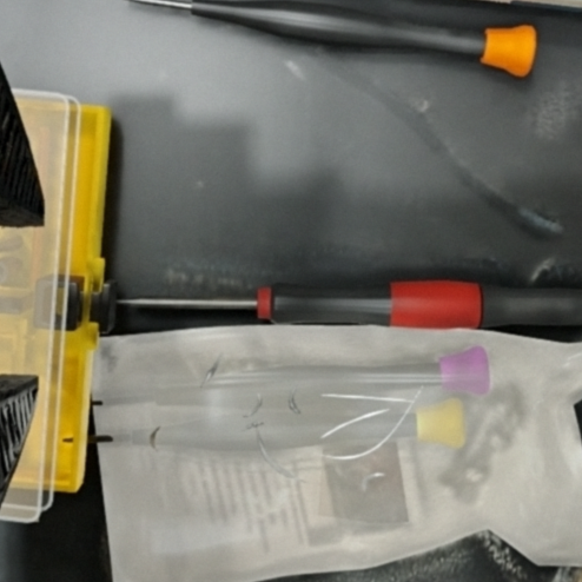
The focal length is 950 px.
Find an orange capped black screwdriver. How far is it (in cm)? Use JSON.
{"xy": [344, 22], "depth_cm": 26.6}
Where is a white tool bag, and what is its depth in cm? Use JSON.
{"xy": [197, 497], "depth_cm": 28.0}
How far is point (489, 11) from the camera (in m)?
0.278
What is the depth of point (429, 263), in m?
0.284
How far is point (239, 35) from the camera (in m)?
0.276
